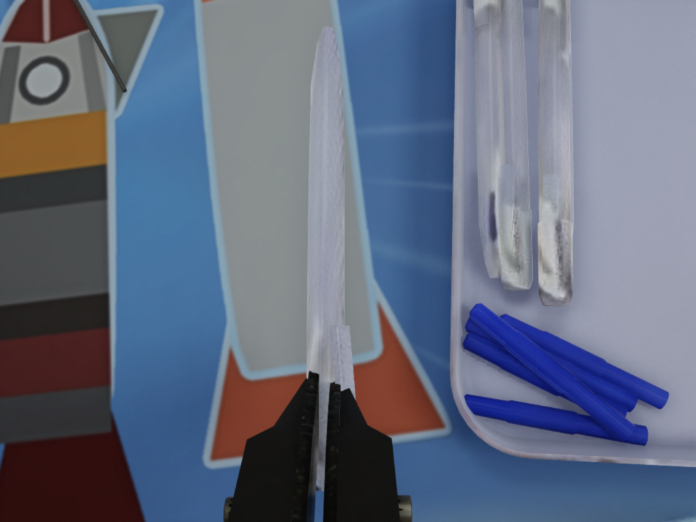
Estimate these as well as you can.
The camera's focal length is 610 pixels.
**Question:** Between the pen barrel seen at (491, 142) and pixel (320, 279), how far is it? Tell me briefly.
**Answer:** Close to 8.3 cm.

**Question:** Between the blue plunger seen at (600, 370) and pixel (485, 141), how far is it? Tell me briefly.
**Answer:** Close to 8.2 cm.

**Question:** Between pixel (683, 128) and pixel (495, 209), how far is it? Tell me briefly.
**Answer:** Close to 7.4 cm.

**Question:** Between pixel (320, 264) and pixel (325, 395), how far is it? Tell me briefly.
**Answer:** Close to 3.4 cm.

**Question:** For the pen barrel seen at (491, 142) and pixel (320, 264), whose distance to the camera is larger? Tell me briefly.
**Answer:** It's the pen barrel seen at (491, 142).

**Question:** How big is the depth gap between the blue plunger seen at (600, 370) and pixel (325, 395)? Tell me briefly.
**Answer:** Just about 3.8 cm.

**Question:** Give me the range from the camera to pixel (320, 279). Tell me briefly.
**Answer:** Its depth is about 15.8 cm.

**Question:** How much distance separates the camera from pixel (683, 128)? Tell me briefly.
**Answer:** The depth is 20.9 cm.

